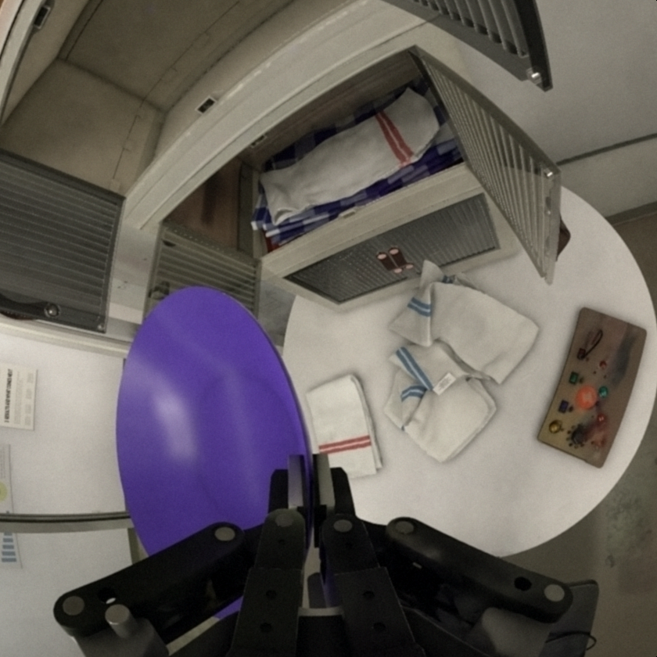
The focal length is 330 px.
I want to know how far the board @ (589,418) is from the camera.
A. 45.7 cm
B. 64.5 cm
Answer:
A
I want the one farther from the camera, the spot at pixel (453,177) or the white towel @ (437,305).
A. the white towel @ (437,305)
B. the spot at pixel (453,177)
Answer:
A
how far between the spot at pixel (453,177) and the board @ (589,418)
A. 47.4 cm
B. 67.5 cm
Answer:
A
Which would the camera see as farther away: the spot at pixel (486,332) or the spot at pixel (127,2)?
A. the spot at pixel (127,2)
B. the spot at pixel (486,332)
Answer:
B
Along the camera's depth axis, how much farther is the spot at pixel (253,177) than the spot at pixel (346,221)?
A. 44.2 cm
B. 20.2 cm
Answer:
B
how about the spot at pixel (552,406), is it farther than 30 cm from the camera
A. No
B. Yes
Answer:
B
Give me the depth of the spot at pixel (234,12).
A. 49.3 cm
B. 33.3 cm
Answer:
B
